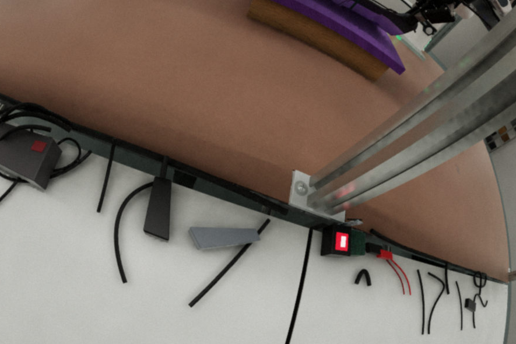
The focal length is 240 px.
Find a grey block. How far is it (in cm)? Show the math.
Pixel: (237, 238)
Opposite edges: (191, 238), (259, 238)
Span in the image = 259 - 191 = 68 px
Real span ≈ 6.6 cm
Distance = focal length × real span / span in the image = 240 × 6.6 / 68 = 23.3 cm
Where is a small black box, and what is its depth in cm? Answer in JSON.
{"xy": [353, 240], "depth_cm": 26.1}
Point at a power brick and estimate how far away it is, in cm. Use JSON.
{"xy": [16, 155], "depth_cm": 17.5}
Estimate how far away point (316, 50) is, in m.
0.415
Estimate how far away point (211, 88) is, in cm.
29.3
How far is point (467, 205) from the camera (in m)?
0.426
